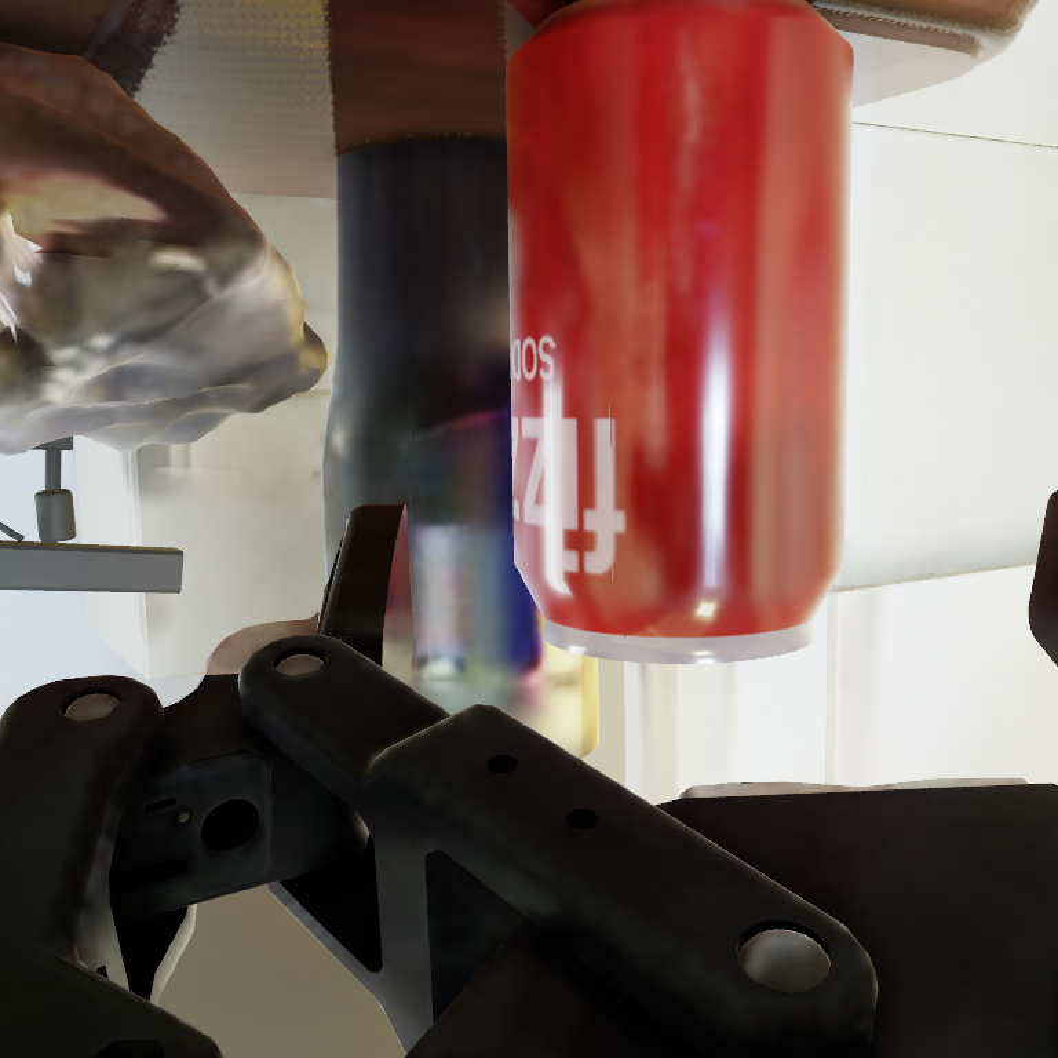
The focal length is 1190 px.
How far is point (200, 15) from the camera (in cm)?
22.0
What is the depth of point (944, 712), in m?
0.361
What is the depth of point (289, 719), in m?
0.107
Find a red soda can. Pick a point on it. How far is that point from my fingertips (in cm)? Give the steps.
Where the fingertips would meet: pixel (711, 521), depth ≈ 17.4 cm
Red soda can: pixel (730, 128), depth ≈ 20.3 cm
Ahead = object depth − fingertip depth = 20.3 − 17.4 = 2.9 cm
Right of the fingertips ≈ 0.8 cm
Down from the fingertips ≈ -6.7 cm
Distance = √(ahead² + right² + down²) = √(2.9² + 0.8² + (-6.7)²) = 7.3 cm
